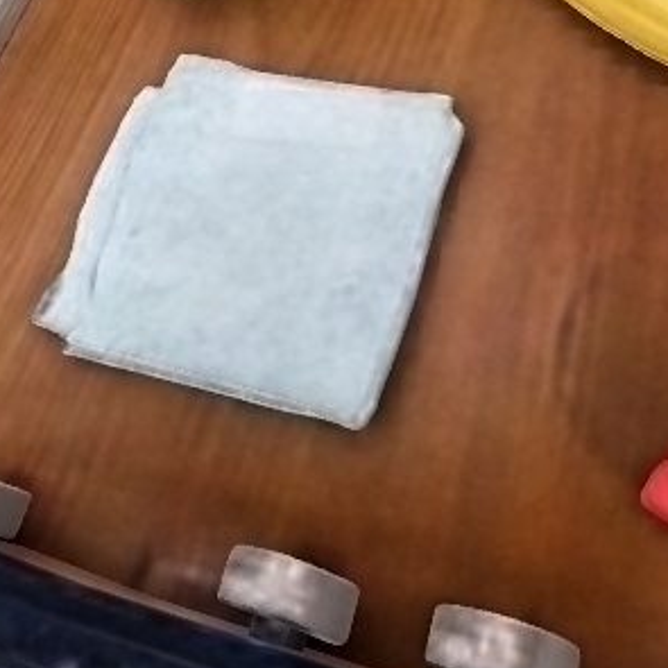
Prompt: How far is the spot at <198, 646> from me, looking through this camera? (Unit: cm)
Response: The spot at <198, 646> sits about 16.1 cm away.

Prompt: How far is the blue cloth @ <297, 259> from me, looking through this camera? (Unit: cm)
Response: Its depth is about 23.0 cm.

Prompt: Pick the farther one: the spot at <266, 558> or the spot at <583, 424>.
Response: Probably the spot at <583, 424>.

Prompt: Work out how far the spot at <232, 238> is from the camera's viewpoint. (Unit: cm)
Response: Somewhere near 23.8 cm.

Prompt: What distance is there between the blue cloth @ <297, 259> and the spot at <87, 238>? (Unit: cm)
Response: That's roughly 7.2 cm.

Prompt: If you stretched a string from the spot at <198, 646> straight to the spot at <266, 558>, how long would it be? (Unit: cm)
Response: Straight line: 2.0 cm.

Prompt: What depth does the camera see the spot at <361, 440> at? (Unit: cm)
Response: 21.3 cm from the camera.

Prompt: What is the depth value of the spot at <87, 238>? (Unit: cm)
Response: Maybe 25.6 cm.

